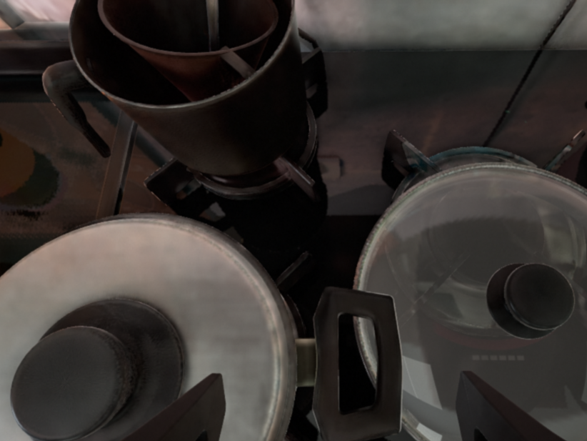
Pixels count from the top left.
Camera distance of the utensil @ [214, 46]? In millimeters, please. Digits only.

300

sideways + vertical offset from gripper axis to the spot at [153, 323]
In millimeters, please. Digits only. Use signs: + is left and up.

[90, -23]

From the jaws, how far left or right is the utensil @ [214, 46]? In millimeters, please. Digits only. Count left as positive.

104

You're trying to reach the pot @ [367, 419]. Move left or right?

right

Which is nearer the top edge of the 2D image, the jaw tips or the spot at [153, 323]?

the spot at [153, 323]

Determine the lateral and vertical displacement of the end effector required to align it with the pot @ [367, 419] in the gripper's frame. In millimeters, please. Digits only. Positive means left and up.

[-13, -74]

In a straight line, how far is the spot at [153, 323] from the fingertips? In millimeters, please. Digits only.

112

